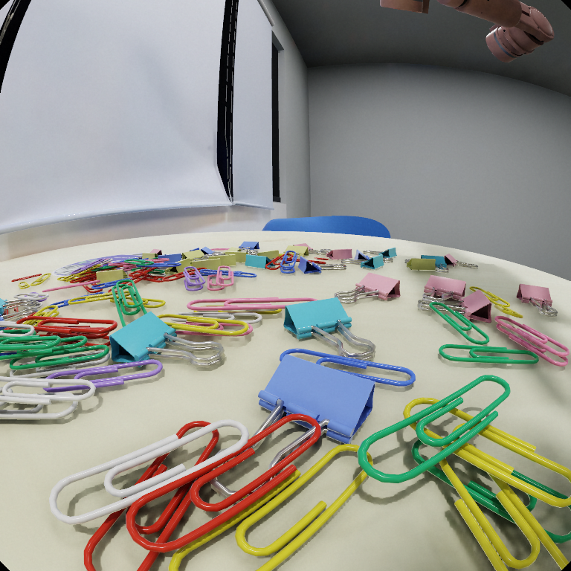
Let me know the depth of the green paper clip seen at (363,453). 2.8 centimeters
What is the Euclidean distance between the spot at (256,262) and the spot at (285,556)? 17.4 centimeters
How much distance separates the camera from the white paper clip seen at (175,444)? 3.4 centimeters
Need depth of the blue binder clip seen at (332,402) from the camera. 4.4 centimeters
